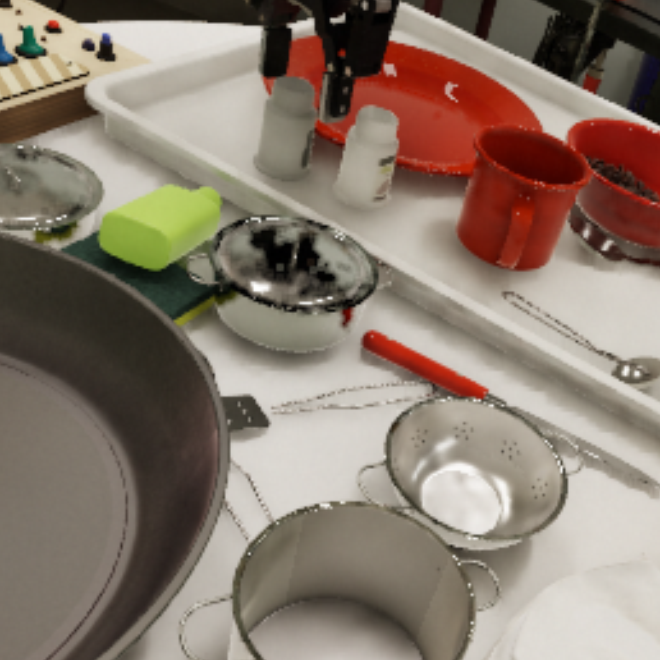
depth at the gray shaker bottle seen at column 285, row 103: 68 centimetres.
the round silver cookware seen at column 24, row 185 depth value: 60 centimetres.
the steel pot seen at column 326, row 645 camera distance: 41 centimetres.
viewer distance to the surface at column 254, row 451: 50 centimetres.
